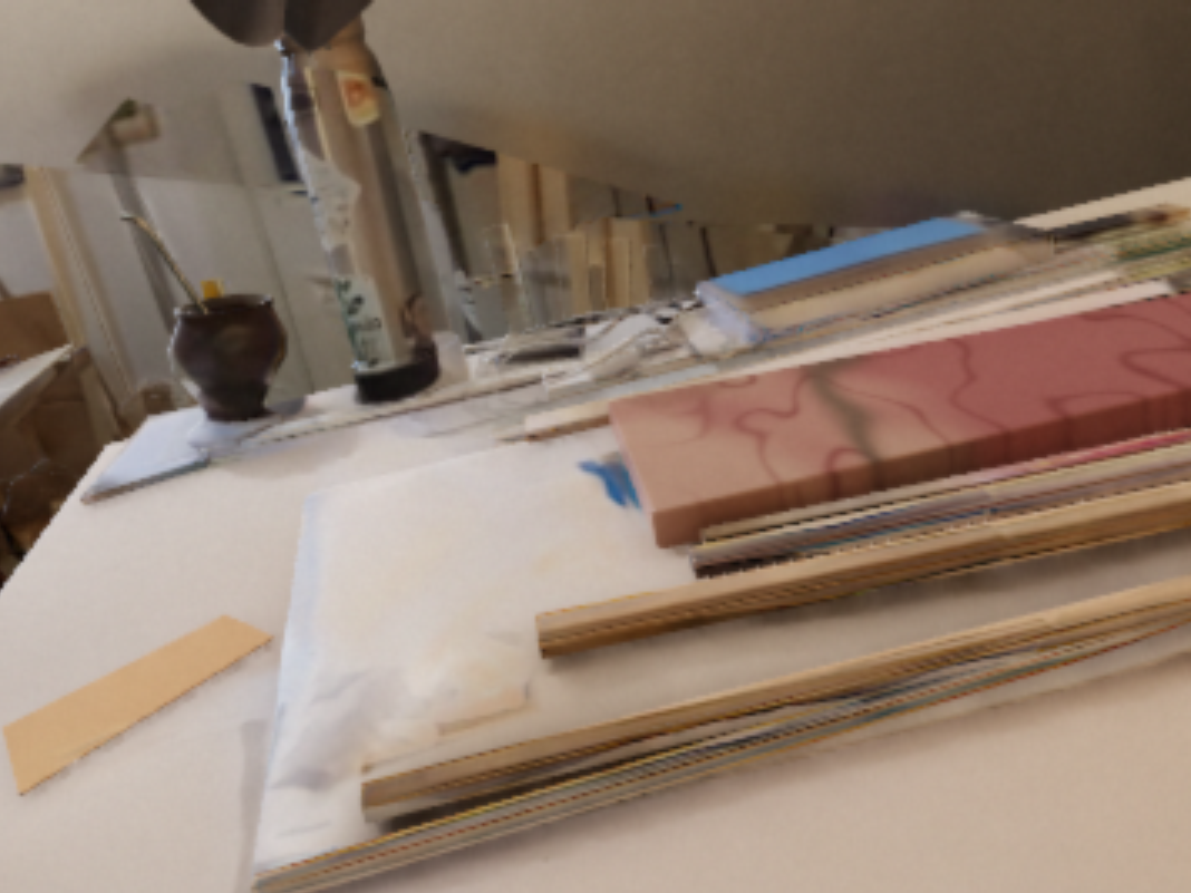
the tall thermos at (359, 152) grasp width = 82 millimeters.
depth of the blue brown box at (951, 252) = 888 millimeters.
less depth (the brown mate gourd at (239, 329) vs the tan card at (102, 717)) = The tan card.
